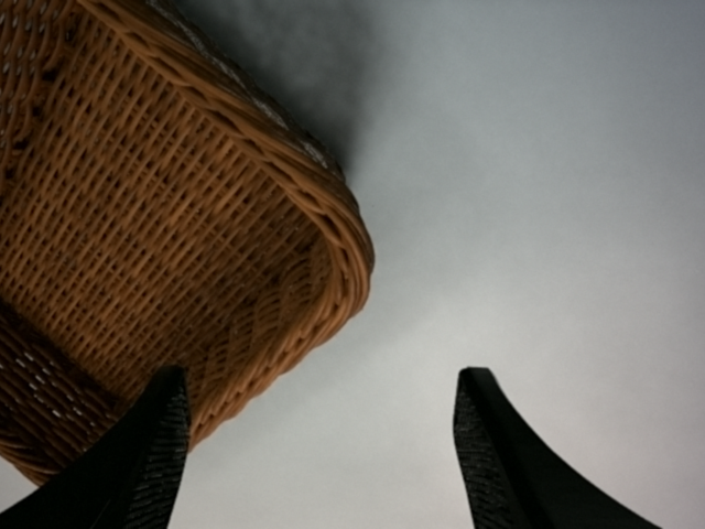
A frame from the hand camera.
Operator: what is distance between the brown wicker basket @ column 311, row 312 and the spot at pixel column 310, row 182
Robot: Roughly 5.3 cm.
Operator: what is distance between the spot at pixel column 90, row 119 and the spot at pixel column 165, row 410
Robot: Roughly 20.5 cm.
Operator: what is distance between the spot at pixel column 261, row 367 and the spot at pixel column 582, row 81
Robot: Roughly 16.1 cm.
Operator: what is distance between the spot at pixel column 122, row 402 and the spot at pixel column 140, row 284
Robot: Roughly 10.8 cm.
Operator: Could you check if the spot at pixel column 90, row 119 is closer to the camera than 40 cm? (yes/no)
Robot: Yes.
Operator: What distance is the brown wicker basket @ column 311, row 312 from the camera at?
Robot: Roughly 22.9 cm.
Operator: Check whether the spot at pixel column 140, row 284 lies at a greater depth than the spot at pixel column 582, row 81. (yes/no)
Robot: Yes.
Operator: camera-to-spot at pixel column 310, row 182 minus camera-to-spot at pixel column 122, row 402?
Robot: Roughly -21.0 cm.
